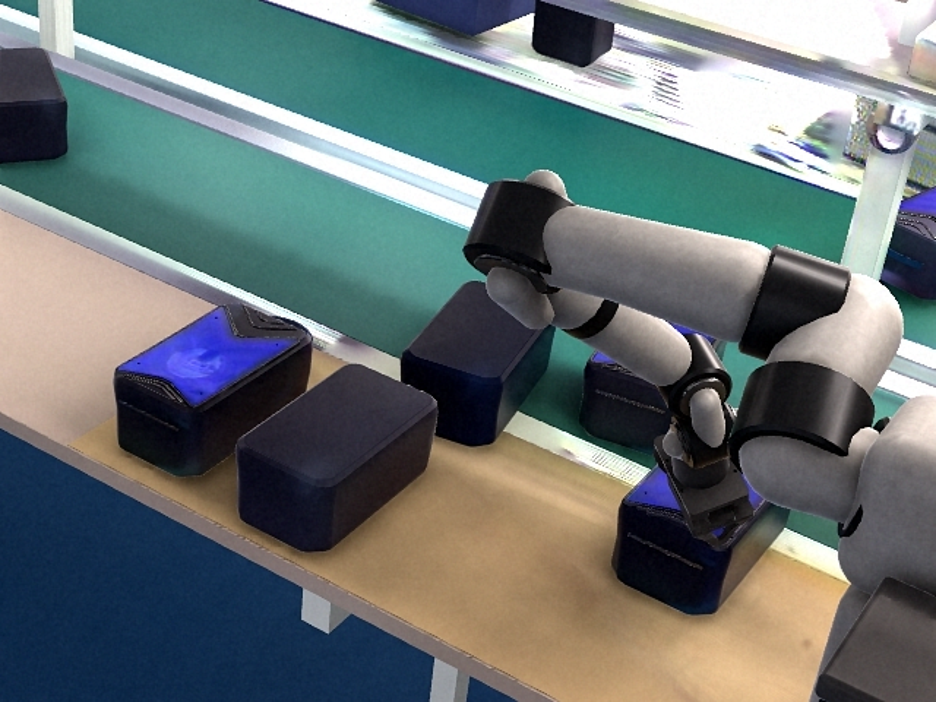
Measure longest side of the plain dark box at pixel (300, 492). Tell me briefly. Estimated 26 cm.
What is the width of the plain dark box at pixel (300, 492)? Answer in a sentence. It's about 16 cm across.
I'd like the distance from the camera to the plain dark box at pixel (300, 492). Answer in a sentence. That's 170 cm.
